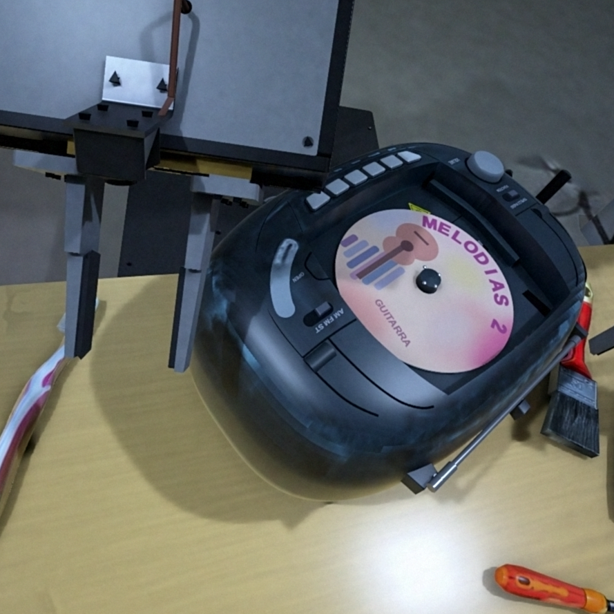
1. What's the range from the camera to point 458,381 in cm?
30.7 centimetres
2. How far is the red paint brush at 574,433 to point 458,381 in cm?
19.0 centimetres
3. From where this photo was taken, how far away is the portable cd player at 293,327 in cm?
27.4 centimetres
